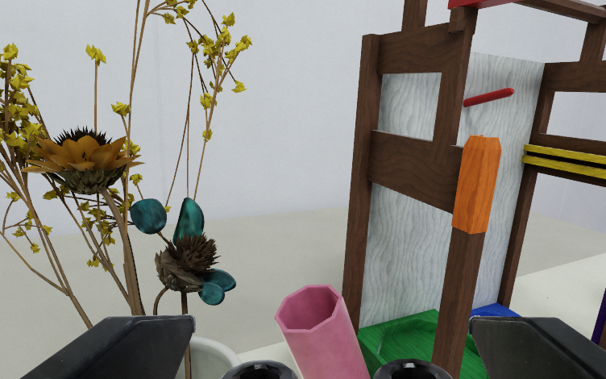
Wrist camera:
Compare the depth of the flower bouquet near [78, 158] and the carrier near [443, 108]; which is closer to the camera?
The flower bouquet is nearer the lens.
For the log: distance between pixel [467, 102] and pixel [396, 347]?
About 0.224 m apart.
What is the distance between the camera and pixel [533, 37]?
0.972 m from the camera.
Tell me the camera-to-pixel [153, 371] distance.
I'd say 0.081 m.
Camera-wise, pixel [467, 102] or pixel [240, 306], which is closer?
Looks like pixel [467, 102].
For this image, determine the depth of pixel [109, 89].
Roughly 0.605 m.
